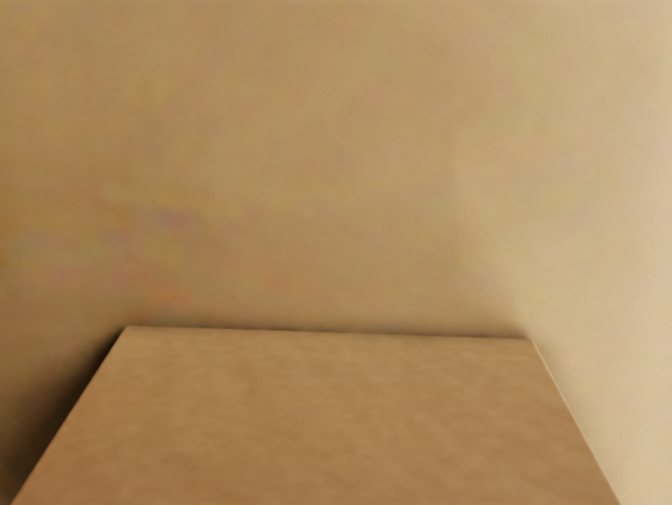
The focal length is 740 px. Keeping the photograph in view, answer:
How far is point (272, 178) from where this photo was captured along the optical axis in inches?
3.97

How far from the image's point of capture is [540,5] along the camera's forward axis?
9.3 cm

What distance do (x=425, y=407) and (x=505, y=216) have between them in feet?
0.098

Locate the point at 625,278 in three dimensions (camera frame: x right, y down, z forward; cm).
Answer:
(4.0, 0.4, 10.5)

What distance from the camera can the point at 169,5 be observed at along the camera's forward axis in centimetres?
9.3

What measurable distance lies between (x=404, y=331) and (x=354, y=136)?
29 millimetres

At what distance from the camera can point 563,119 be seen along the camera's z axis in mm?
98

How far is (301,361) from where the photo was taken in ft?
0.323

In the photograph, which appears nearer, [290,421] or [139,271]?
[290,421]

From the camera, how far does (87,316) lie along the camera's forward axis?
10.8 cm

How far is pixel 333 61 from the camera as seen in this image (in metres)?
0.096

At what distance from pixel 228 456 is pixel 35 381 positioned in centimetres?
4.8

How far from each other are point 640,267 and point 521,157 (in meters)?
0.024

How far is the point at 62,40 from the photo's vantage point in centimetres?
9.5

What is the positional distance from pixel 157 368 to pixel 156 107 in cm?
3.4

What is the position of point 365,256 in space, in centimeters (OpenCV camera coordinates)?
(0.4, 0.1, 10.4)

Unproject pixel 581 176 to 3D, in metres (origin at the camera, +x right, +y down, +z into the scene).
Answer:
(0.033, -0.010, 0.100)

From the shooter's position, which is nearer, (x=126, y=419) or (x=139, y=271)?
(x=126, y=419)

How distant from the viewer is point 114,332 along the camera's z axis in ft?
0.357

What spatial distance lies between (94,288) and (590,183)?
2.79 inches
